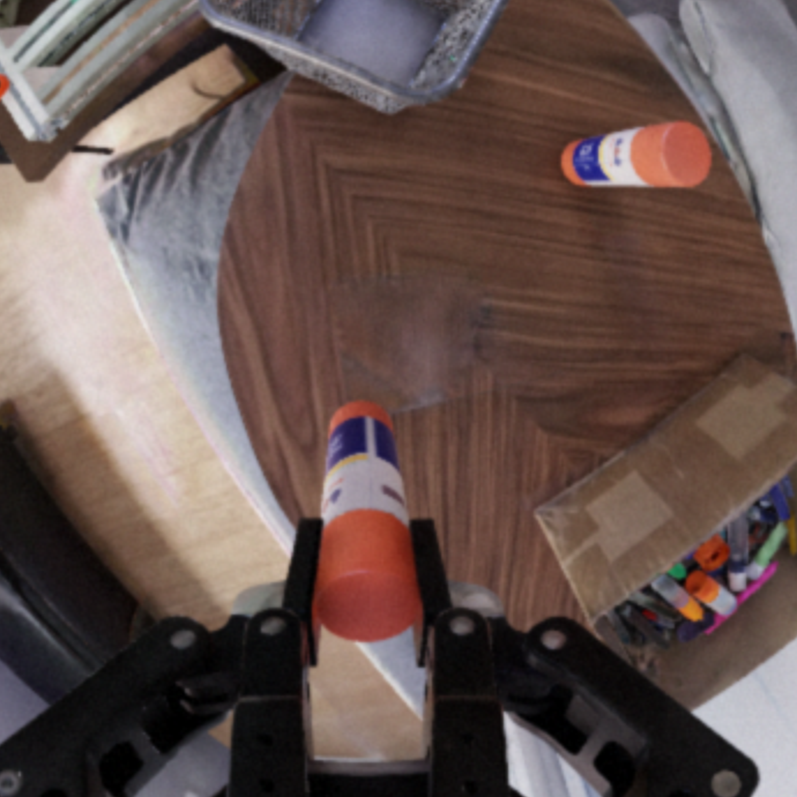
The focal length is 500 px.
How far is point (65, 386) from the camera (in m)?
1.406
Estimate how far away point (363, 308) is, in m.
0.280
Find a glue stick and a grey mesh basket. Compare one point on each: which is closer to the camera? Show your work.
Glue stick: pixel (368, 430), depth ≈ 17.7 cm
Grey mesh basket: pixel (416, 54), depth ≈ 23.0 cm
Comparison: 17.7 < 23.0
Answer: glue stick
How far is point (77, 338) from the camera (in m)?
1.352
